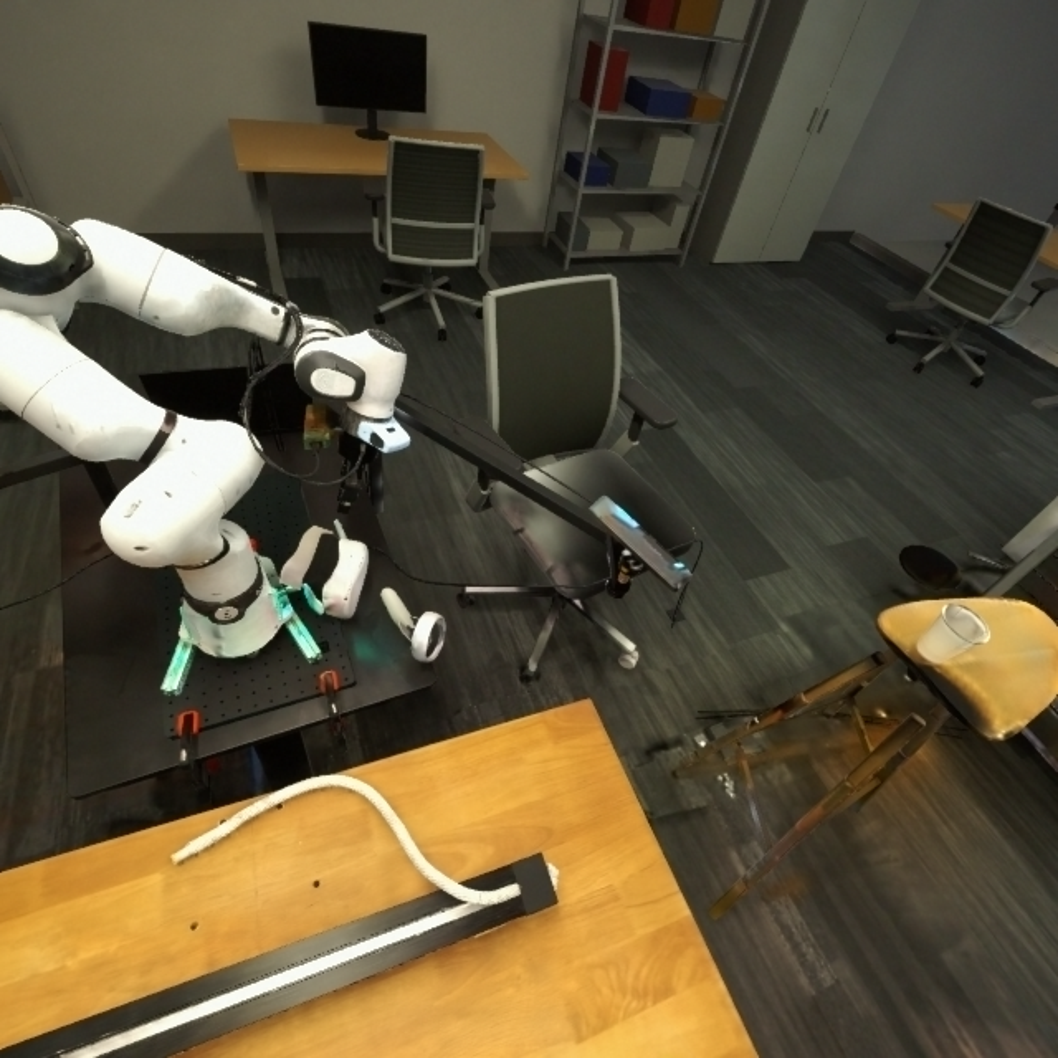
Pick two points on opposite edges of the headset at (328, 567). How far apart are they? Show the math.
True size ≈ 15.0 cm
Edge pixels: (299, 544), (360, 592)
Apparent size = √((360 - 299)² + (592 - 544)²) = 78 px
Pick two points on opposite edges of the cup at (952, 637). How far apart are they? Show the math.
True size ≈ 9.0 cm
Edge pixels: (940, 612), (959, 652)
Apparent size = √((959 - 940)² + (652 - 612)²) = 44 px
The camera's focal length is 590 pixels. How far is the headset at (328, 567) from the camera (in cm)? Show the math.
Distance = focal length × true size / apparent size = 590 × 15.0 / 78 = 113.5 cm
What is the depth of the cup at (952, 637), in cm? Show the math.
Distance = focal length × true size / apparent size = 590 × 9.0 / 44 = 120.7 cm
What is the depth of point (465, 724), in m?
1.83
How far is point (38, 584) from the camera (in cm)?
195.1
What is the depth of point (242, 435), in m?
0.88
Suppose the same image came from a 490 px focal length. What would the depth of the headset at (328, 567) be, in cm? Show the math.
Distance = focal length × true size / apparent size = 490 × 15.0 / 78 = 94.2 cm
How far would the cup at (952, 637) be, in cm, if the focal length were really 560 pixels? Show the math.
Distance = focal length × true size / apparent size = 560 × 9.0 / 44 = 114.5 cm
